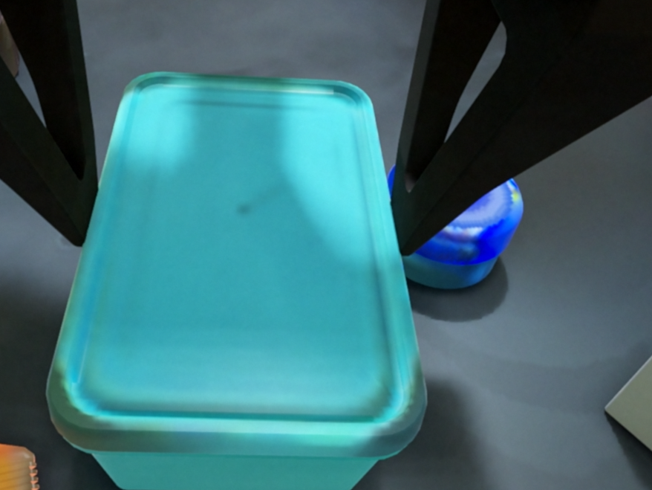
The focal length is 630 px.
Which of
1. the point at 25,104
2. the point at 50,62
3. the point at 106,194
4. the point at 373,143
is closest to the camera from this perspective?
the point at 25,104

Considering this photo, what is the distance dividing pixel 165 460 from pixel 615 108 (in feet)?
0.316

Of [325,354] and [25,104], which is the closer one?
[25,104]

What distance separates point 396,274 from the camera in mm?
135

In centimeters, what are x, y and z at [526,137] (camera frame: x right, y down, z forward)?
(2.9, -1.6, 9.5)

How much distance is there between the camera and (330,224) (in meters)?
0.144

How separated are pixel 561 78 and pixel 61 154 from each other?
0.276ft

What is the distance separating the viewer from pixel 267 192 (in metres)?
0.148

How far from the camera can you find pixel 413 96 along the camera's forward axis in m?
0.135

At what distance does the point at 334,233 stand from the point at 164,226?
0.038 meters

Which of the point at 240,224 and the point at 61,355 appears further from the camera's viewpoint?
the point at 240,224

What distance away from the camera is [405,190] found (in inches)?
5.39

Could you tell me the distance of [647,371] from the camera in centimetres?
15.4

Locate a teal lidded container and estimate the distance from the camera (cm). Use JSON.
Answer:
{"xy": [194, 221], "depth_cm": 13.9}

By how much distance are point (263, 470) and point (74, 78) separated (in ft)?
0.283

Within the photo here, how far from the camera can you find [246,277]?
13.1 centimetres

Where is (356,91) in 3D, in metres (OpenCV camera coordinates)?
(0.008, -0.043, 0.178)

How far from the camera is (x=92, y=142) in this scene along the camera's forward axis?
13.4cm
